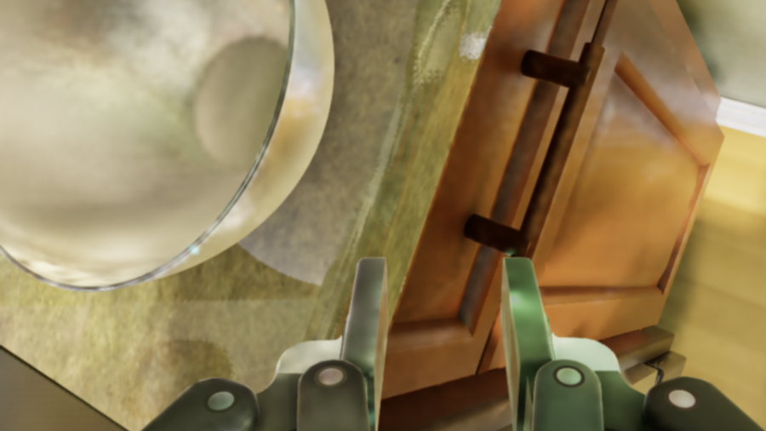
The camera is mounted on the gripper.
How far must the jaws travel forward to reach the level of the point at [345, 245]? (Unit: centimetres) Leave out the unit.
4.8
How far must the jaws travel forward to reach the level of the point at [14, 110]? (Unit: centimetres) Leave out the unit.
7.3
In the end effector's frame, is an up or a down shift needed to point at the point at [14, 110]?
up
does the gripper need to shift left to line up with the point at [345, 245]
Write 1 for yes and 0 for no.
1
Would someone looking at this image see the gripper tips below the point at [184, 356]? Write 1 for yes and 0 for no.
0
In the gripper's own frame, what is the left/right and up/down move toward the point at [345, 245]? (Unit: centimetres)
3.0 left, then 1.8 down
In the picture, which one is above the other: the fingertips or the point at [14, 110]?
the point at [14, 110]
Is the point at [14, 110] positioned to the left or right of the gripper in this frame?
left
